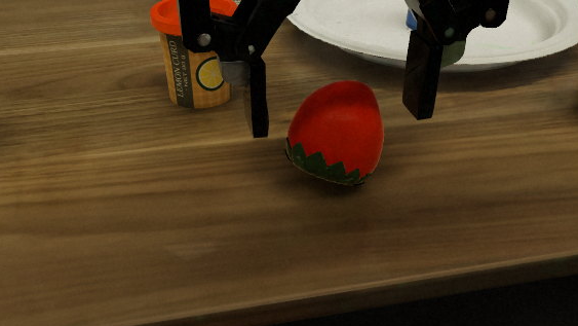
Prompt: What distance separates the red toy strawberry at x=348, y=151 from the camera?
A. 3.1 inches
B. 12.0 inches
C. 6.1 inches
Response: B

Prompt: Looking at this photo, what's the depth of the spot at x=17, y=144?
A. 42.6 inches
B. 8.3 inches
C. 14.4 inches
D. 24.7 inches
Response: C

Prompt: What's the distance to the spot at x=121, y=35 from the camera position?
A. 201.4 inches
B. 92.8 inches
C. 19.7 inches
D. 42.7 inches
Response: C

